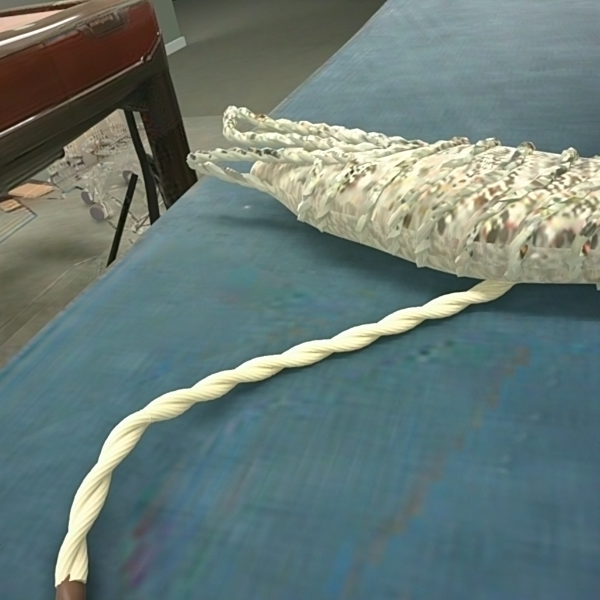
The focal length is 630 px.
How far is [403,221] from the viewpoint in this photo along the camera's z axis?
192 millimetres

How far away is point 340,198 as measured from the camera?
0.682ft

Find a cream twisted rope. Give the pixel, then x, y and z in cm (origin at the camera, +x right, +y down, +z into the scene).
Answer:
[93, 485], at (-4.6, 4.1, 14.0)

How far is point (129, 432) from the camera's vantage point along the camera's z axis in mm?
150

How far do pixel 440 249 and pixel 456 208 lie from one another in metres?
0.013

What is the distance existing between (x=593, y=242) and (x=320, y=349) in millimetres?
79

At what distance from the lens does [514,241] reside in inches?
6.80

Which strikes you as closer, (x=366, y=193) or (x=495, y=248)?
(x=495, y=248)

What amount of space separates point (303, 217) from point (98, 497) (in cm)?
11.9

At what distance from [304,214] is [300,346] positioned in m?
0.058

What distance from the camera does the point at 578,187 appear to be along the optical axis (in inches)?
6.65

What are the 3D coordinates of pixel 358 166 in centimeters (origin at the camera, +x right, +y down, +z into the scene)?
(2.0, -4.4, 20.9)

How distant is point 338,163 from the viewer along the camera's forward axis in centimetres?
21.5

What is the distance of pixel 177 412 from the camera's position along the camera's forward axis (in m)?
0.160

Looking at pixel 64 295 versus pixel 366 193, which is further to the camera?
pixel 64 295

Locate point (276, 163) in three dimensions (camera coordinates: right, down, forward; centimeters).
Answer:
(-0.9, -5.2, 24.1)

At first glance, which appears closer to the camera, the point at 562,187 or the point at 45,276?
the point at 562,187

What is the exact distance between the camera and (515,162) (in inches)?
7.08
